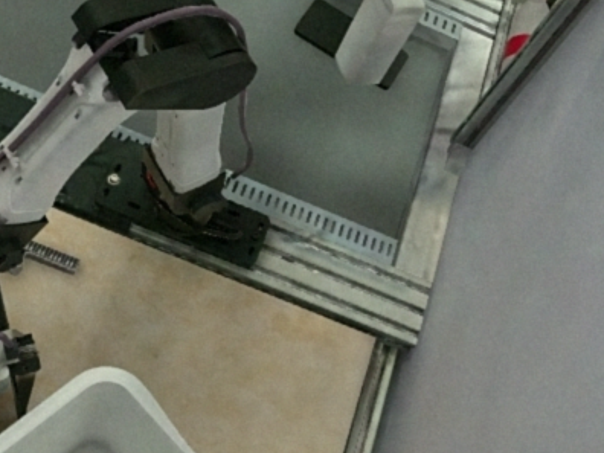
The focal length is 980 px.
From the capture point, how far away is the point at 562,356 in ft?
2.498

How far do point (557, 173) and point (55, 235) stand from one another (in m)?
0.555

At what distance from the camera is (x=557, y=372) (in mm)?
758

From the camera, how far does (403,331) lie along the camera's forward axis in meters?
1.191

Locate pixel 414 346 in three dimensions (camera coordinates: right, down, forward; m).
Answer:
(0.135, 0.144, 1.182)

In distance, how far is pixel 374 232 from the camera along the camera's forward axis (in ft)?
4.053

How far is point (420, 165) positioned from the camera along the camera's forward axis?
1.313 metres

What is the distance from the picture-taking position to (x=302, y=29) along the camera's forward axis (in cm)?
138.3

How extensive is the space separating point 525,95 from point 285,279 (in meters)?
0.360

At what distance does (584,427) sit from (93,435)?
53.1 centimetres

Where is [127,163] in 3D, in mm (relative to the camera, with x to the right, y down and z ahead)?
(-206, -74, 1160)

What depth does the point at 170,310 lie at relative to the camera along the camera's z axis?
3.642 feet

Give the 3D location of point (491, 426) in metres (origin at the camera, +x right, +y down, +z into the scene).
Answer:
(0.164, 0.172, 0.847)

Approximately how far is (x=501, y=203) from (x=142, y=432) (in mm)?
452

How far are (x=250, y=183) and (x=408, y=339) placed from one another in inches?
10.65

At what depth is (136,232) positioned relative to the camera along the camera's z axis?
3.748ft

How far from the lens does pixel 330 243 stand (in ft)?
3.958
